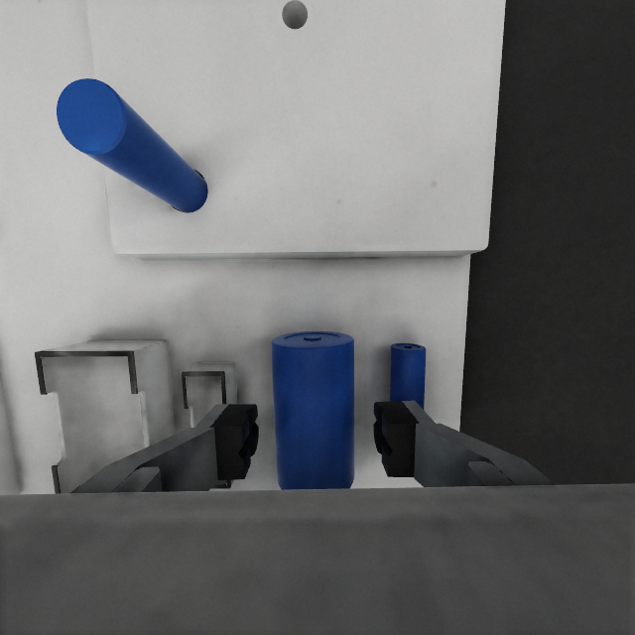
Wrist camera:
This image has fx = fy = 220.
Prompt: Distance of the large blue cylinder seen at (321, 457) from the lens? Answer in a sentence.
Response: The camera is 7.7 cm from the large blue cylinder seen at (321, 457).

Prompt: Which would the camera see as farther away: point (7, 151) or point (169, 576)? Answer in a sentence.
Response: Point (7, 151), it's more distant.

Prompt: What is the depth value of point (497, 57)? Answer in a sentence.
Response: It's about 8.0 cm away.

